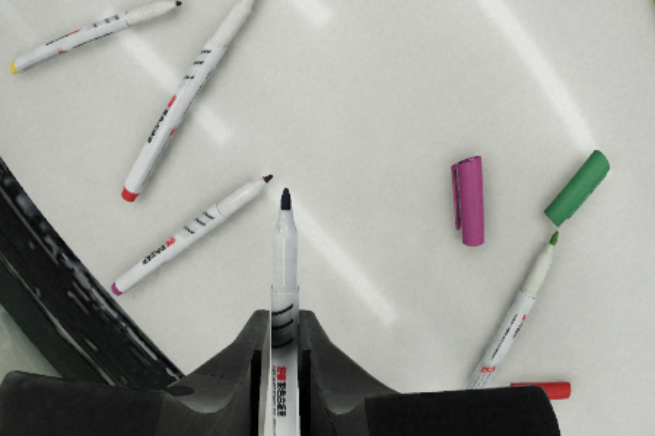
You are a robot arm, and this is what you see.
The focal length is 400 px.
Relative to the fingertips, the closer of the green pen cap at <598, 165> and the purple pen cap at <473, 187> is the purple pen cap.
